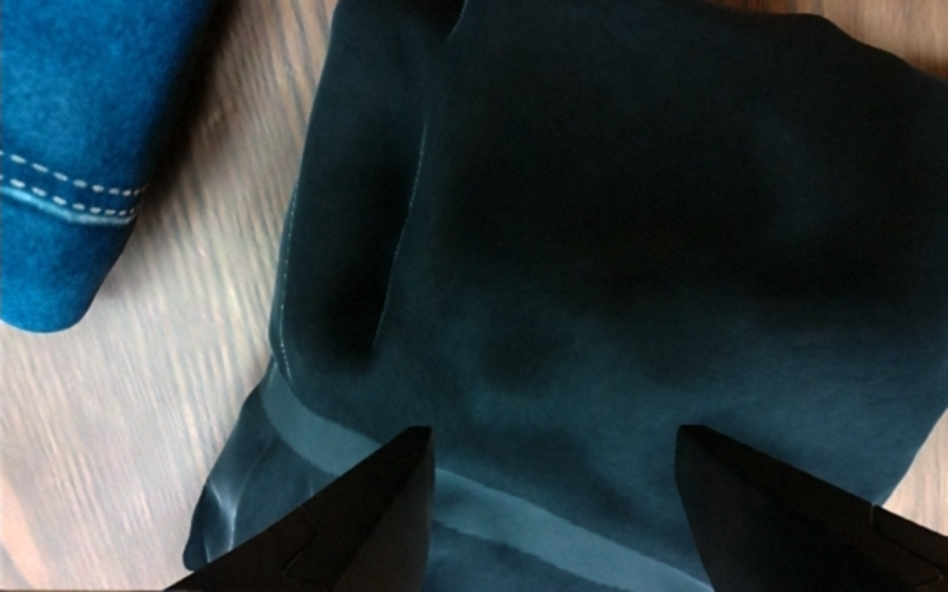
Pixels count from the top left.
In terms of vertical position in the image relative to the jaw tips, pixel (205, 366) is further up.
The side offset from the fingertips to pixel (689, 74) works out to 2.5 centimeters to the right.
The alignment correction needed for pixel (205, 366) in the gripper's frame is 9.7 centimeters to the left and 1.4 centimeters down.
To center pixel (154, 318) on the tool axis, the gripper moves 11.0 centimeters to the left and 0.1 centimeters up.
